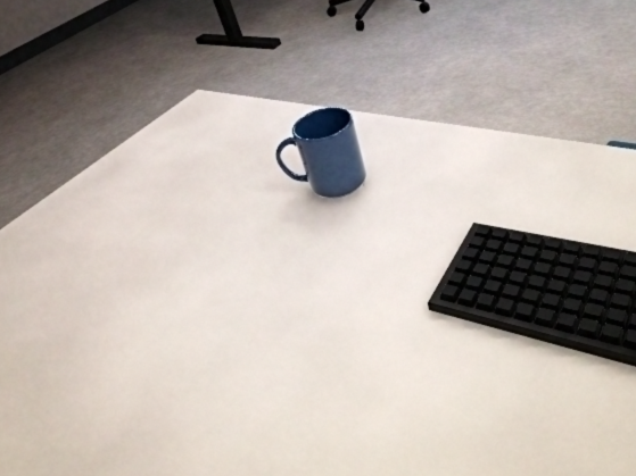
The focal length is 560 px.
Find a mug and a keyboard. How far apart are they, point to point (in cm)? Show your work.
Mug: pixel (321, 130), depth ≈ 76.7 cm
Keyboard: pixel (589, 286), depth ≈ 53.9 cm
Difference in the image plane ≈ 33.5 cm
Depth difference = 76.7 - 53.9 = 22.8 cm
Distance = sqrt(difference in the image plane^2 + depth difference^2) = sqrt(33.5^2 + 22.8^2) = 40.5 cm
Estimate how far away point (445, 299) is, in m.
0.57
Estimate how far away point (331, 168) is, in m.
0.72
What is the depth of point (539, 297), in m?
0.54
